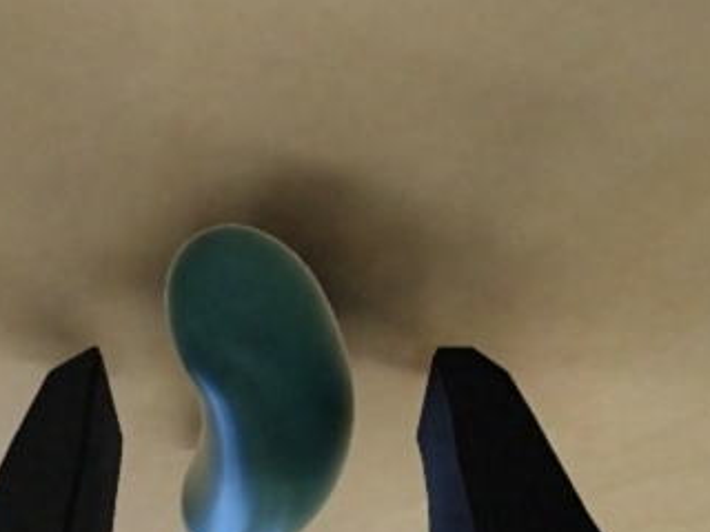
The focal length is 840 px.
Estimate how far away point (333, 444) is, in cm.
11.4
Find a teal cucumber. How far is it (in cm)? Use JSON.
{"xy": [258, 468], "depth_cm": 11.1}
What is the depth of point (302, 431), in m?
0.108
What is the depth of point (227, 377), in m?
0.101
